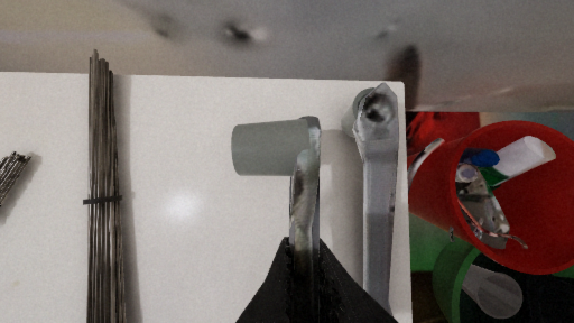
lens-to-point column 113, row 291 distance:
5 inches
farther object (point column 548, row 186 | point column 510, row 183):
Point column 510, row 183
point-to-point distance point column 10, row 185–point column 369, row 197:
11 inches
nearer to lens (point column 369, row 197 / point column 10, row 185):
Point column 369, row 197
